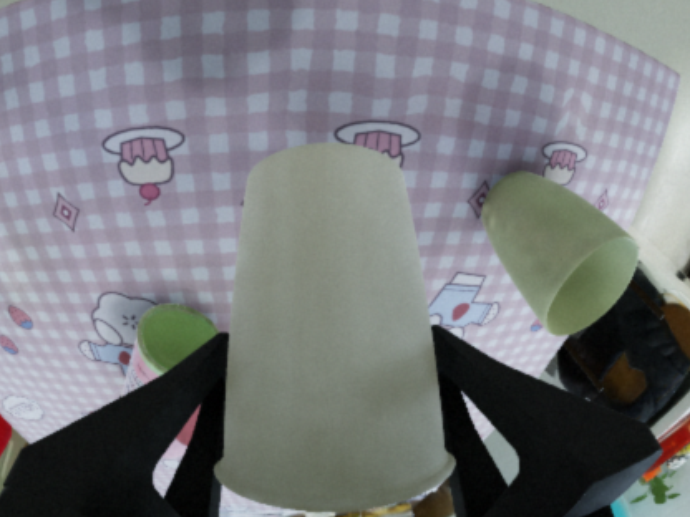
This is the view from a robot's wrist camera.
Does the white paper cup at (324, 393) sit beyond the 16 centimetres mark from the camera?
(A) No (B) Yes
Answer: (A)
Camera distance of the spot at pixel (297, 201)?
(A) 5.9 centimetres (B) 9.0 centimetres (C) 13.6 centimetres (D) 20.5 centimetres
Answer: (B)
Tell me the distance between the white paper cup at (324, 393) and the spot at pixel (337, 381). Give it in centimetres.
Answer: 0.4 centimetres.
